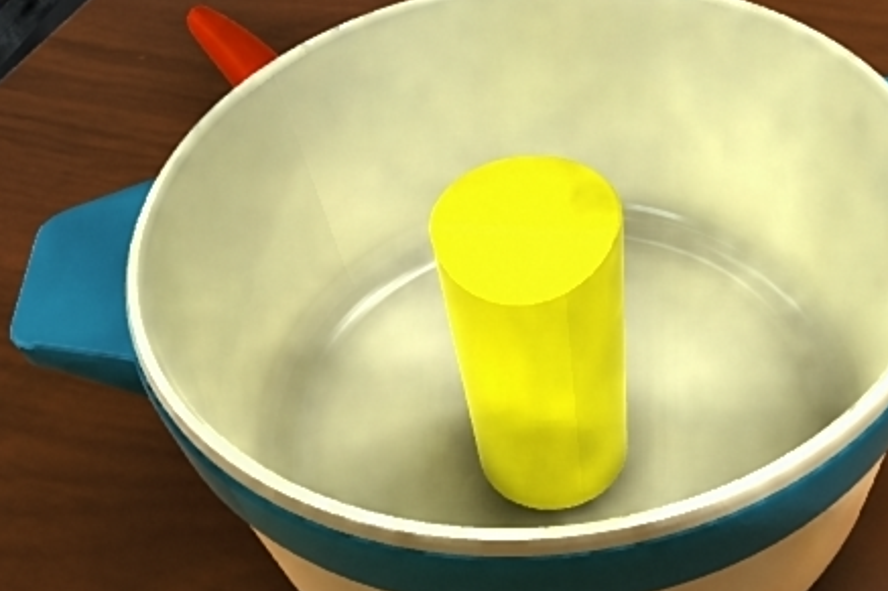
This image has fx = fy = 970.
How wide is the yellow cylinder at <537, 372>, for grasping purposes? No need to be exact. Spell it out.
Three centimetres

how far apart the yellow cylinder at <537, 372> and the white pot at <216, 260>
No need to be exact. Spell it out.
Six centimetres

